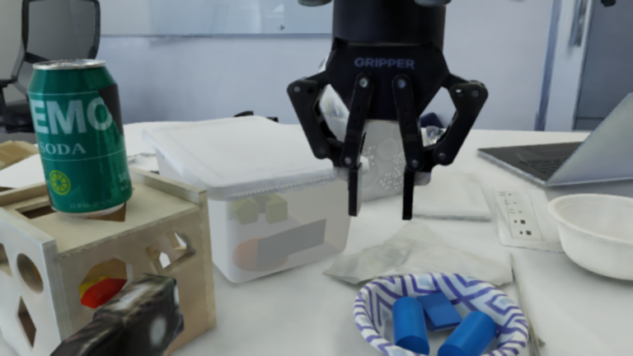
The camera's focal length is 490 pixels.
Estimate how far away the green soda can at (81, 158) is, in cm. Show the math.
Real span: about 12.7 cm
Edge pixels: (68, 60), (90, 217)
Apparent span = sqrt((90 - 68)^2 + (217 - 60)^2) = 159 px
Distance = focal length * real span / apparent span = 490 * 12.7 / 159 = 39.1 cm
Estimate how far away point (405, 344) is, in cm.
41.5
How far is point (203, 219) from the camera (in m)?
0.44
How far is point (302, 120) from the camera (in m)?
0.35
